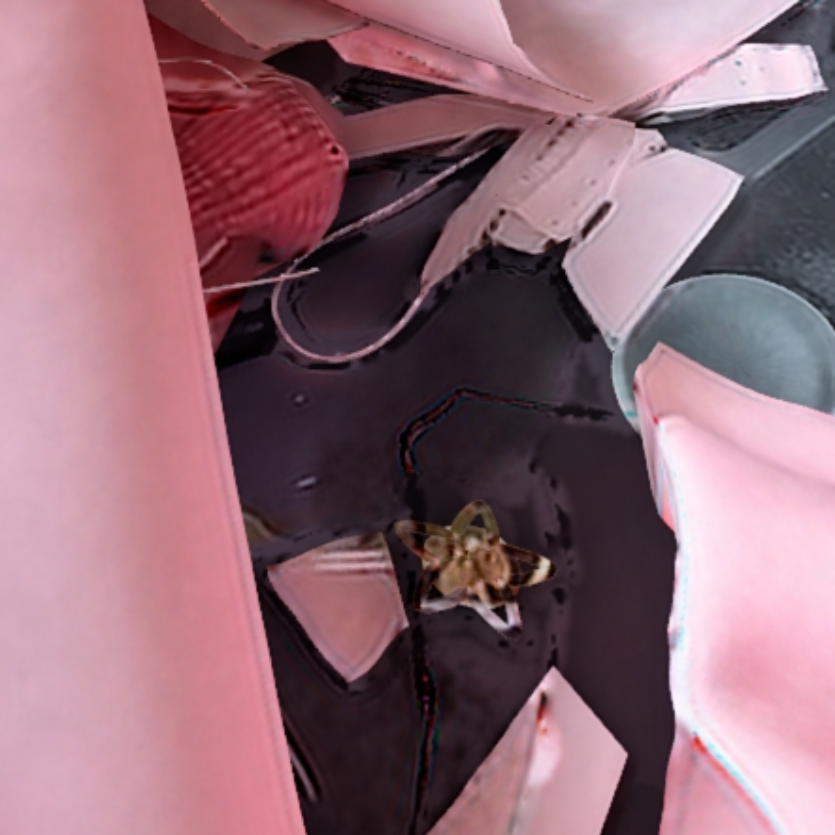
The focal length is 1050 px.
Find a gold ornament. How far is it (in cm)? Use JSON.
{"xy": [481, 570], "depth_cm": 14.9}
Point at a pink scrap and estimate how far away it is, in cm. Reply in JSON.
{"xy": [355, 607], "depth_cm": 15.1}
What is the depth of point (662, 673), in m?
0.142
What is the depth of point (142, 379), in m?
0.104
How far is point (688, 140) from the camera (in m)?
0.190
